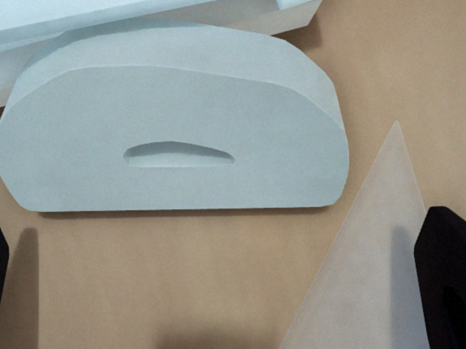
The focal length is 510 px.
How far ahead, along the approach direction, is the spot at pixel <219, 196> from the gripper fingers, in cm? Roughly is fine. approximately 1cm
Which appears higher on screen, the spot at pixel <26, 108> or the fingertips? the spot at pixel <26, 108>
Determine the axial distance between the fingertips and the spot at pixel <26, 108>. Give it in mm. approximately 7mm
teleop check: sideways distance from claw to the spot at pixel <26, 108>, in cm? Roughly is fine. 3cm to the left
